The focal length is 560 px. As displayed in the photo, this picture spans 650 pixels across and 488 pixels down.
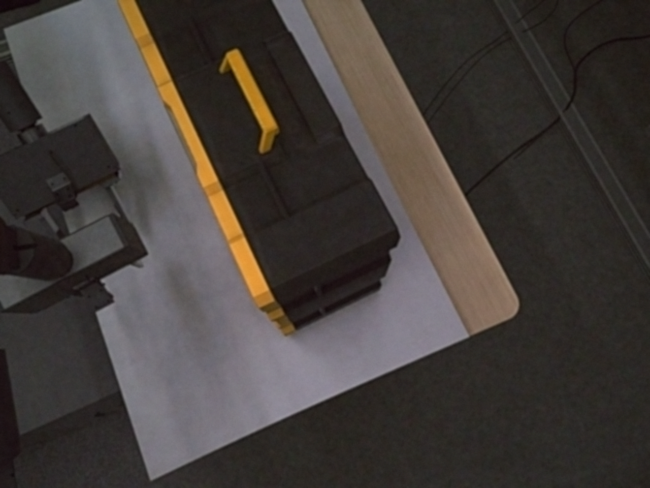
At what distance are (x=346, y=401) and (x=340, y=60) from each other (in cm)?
85.4

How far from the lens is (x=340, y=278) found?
63.9cm

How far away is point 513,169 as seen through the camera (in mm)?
1585

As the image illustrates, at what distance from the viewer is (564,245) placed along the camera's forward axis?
1525 mm

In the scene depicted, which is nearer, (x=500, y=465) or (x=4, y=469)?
(x=4, y=469)

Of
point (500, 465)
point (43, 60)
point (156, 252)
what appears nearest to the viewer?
point (156, 252)

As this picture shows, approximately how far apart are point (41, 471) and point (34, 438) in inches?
9.36

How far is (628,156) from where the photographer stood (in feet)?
5.202

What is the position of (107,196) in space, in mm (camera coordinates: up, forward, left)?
(76, 898, 347)

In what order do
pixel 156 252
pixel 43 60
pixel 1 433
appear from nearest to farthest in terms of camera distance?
pixel 1 433, pixel 156 252, pixel 43 60

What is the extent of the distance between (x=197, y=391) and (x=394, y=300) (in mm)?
317

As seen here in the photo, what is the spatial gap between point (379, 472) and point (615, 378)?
25.42 inches

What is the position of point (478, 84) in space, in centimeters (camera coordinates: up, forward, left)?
(46.8, 165.5, -45.0)

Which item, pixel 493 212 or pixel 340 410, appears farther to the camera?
pixel 493 212

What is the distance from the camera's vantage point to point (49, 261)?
56.0 cm

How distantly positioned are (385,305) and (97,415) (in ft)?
3.167

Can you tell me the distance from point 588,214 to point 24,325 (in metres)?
1.425

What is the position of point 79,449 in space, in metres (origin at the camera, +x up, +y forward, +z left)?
(-0.517, 1.421, 0.618)

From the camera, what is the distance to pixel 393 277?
0.852m

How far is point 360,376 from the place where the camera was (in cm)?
81.6

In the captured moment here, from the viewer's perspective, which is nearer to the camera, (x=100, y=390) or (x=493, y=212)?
(x=100, y=390)

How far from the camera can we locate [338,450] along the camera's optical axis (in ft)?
4.610

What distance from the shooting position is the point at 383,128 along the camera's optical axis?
94.0cm
